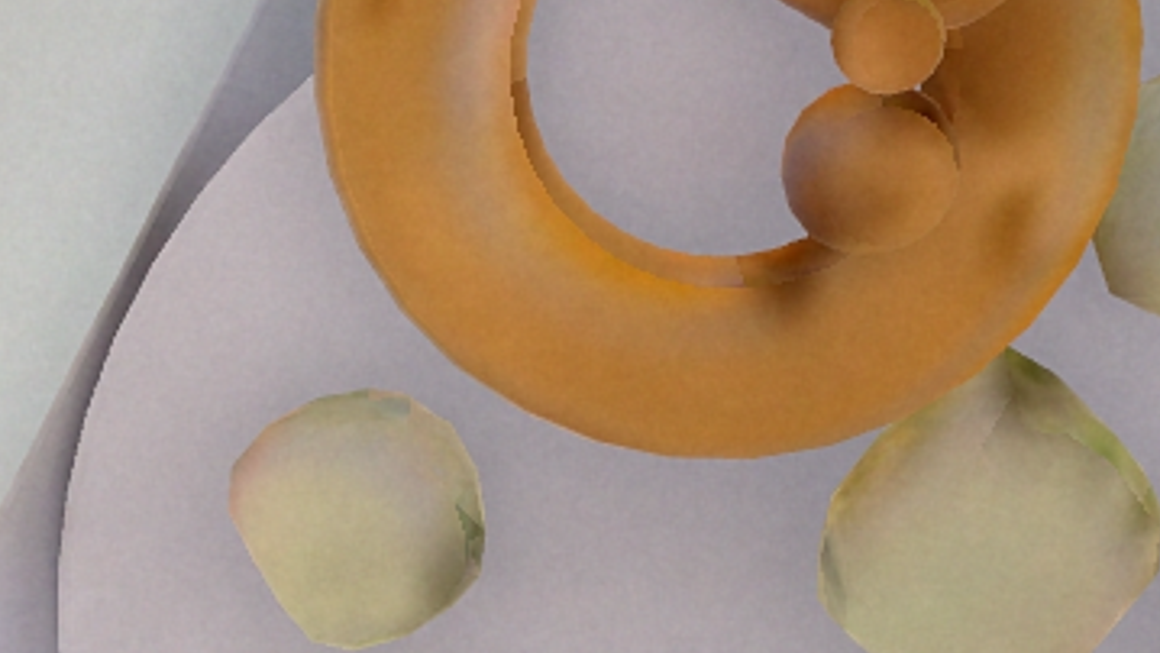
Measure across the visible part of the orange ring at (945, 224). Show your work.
Physical size: about 6.1 cm
Edges: (314, 46), (1143, 46)
Size in the image = 1143 - 314 = 829 px
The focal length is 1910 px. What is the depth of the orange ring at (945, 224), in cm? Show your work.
Depth = focal length * physical size / size in the image = 1910 * 6.1 / 829 = 14.1 cm
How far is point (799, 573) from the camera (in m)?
0.165
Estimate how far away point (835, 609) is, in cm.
15.6
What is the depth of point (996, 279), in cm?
14.3
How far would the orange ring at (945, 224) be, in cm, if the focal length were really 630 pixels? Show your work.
Depth = focal length * physical size / size in the image = 630 * 6.1 / 829 = 4.6 cm
